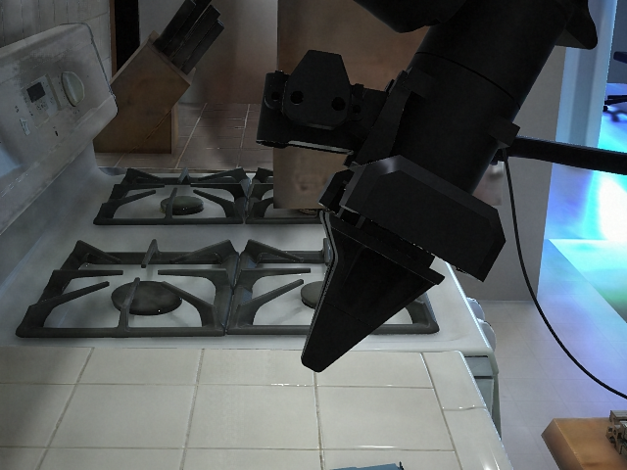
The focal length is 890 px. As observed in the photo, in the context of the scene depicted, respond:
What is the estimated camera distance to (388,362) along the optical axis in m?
0.901

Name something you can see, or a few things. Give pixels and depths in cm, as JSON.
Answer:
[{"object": "knife", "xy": [161, 38], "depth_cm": 170.1}, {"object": "stove burner grate", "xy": [244, 280], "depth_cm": 108.4}]

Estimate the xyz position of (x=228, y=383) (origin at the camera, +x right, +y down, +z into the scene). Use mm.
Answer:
(-80, 141, 847)

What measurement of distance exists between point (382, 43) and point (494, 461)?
70.2 centimetres

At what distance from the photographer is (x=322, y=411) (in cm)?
80.1

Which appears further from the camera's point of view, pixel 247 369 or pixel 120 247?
pixel 120 247

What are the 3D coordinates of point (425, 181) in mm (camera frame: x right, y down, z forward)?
(42, -20, 338)

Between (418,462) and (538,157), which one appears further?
(538,157)

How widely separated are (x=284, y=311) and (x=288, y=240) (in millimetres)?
226

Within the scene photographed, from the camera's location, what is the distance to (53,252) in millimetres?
1227

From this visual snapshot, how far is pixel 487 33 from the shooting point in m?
0.402

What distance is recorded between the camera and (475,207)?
0.340 m

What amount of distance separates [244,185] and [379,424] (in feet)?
2.680

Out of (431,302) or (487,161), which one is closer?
(487,161)

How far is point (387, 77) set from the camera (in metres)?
1.276

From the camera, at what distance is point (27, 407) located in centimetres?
79.1

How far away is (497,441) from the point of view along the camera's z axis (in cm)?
75.8

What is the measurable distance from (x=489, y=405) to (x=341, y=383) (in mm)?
192
